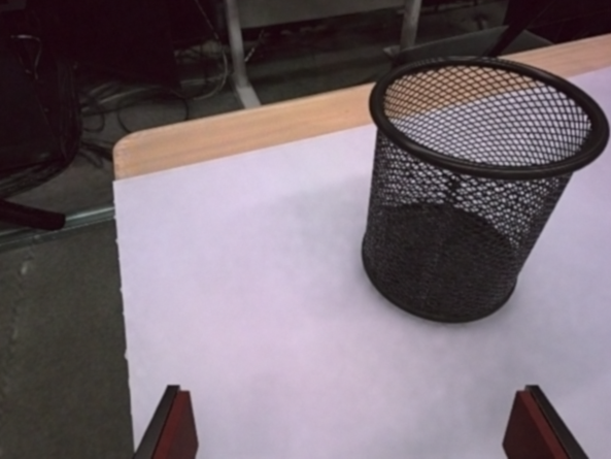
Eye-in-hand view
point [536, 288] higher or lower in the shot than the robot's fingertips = Higher
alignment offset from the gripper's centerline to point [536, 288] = Right by 10.8 centimetres; down by 2.3 centimetres
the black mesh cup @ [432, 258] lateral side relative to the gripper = Right
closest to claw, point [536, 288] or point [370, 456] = Point [370, 456]
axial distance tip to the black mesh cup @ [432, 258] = 6.8 centimetres
